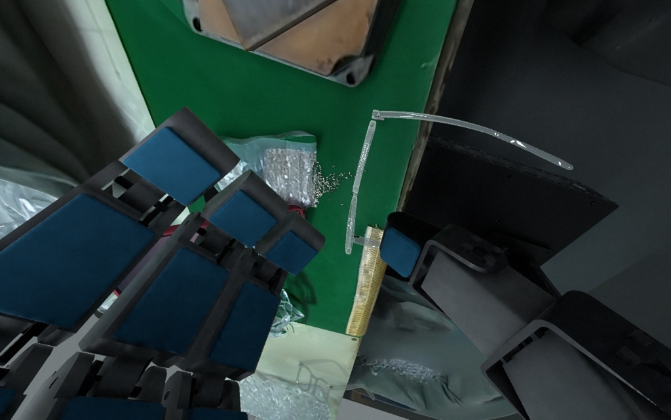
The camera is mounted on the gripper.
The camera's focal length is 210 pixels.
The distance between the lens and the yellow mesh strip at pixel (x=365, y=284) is 301mm.
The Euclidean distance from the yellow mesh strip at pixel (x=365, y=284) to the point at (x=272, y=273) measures 214mm.
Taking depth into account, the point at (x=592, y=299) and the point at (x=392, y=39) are 175mm apart.
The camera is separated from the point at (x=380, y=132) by 186mm.
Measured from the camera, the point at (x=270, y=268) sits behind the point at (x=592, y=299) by 49mm.
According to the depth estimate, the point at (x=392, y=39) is 150mm from the camera.
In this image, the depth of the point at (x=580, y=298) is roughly 66mm.
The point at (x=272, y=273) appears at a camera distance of 116mm.
